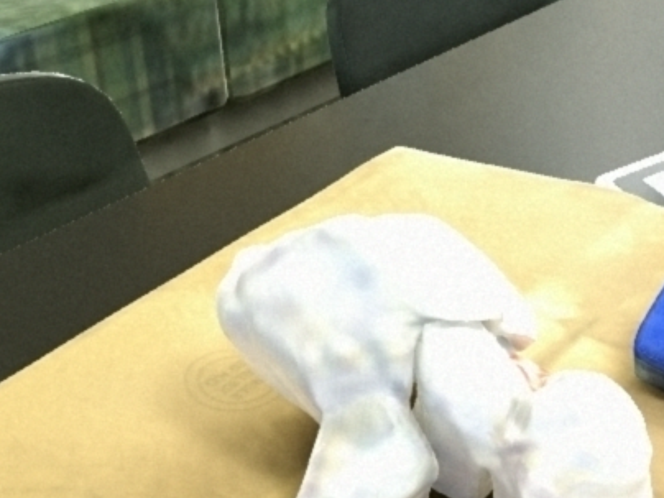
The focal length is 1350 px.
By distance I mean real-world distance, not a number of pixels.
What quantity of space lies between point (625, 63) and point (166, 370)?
1.097 meters

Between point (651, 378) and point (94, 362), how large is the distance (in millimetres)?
222

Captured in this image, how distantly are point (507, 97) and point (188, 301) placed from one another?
3.053ft

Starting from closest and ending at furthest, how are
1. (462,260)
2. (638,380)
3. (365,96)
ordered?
(462,260) → (638,380) → (365,96)

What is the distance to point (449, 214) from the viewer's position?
0.652 m

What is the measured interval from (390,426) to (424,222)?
0.086 m

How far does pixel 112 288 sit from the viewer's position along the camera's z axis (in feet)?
3.809

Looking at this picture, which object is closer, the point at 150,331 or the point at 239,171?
the point at 150,331

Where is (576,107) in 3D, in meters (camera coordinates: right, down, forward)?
(0.257, -0.149, 1.434)

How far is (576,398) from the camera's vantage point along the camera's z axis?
424mm

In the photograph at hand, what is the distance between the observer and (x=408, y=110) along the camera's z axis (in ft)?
4.795

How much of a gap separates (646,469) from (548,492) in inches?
1.29

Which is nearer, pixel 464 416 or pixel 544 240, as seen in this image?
pixel 464 416

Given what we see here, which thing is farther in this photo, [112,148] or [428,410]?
[112,148]

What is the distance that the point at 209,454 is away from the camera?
50.0 cm

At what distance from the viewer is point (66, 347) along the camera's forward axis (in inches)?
22.50

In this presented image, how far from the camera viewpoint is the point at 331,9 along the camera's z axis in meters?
1.622

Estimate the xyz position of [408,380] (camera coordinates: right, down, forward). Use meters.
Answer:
(0.025, 0.043, 0.444)

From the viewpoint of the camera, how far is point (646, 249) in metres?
0.604

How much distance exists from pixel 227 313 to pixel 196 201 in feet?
2.748

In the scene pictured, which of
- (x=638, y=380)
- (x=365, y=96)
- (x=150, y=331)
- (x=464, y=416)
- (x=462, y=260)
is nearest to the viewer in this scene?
(x=464, y=416)

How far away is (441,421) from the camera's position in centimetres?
43.9

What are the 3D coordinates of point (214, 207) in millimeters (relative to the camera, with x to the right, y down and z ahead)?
(-112, -39, 1286)
